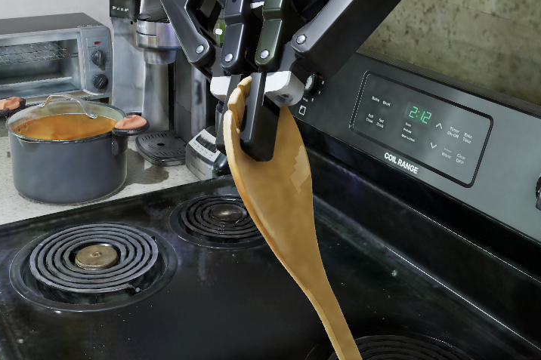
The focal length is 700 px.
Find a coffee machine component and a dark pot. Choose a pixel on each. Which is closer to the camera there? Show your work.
Coffee machine component: pixel (161, 142), depth ≈ 156.3 cm
Dark pot: pixel (105, 161), depth ≈ 130.9 cm
Compare the depths: 130.9 < 156.3
Answer: dark pot
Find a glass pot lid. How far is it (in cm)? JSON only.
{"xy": [69, 123], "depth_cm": 129.7}
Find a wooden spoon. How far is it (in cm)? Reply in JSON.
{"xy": [268, 198], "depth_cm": 33.4}
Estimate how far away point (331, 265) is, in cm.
104.7
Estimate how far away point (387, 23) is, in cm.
117.7
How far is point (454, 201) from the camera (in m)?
0.913
